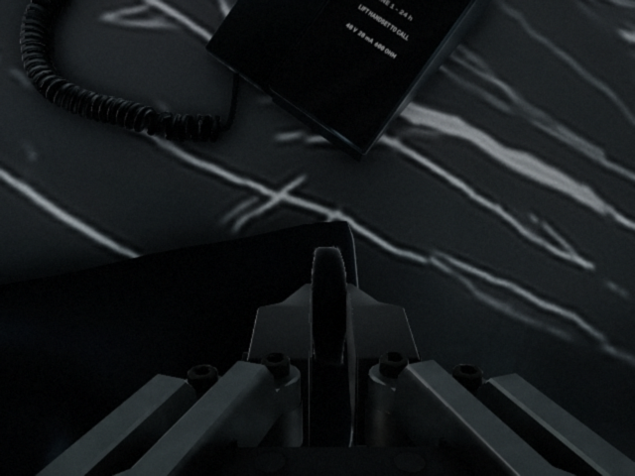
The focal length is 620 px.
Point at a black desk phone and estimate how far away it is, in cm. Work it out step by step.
Location: (338, 76)
Edges: (326, 4), (423, 86)
Size in pixels = √((423 − 326)² + (86 − 4)²) = 127 px
Actual size ≈ 8.0 cm
Depth = focal length × actual size ÷ size in pixels = 620 × 8.0 ÷ 127 = 39.1 cm
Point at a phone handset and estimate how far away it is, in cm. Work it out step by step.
Location: (246, 31)
Edges: (233, 6), (295, 46)
Size in pixels = √((295 − 233)² + (46 − 6)²) = 74 px
Actual size ≈ 4.6 cm
Depth = focal length × actual size ÷ size in pixels = 620 × 4.6 ÷ 74 = 38.5 cm
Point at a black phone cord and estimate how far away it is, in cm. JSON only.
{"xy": [37, 60], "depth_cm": 36.7}
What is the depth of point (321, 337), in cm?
16.7
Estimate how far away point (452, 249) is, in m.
0.365
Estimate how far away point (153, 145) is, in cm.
37.1
